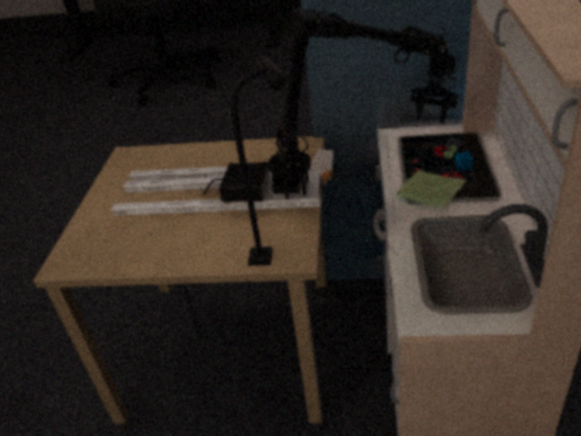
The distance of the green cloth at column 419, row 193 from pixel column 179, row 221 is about 0.5m.
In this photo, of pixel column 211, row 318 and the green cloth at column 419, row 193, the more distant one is pixel column 211, row 318.
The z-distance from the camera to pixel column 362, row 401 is 1.4m.
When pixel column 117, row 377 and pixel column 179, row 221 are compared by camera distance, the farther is pixel column 117, row 377.
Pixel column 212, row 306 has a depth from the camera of 1.8m.
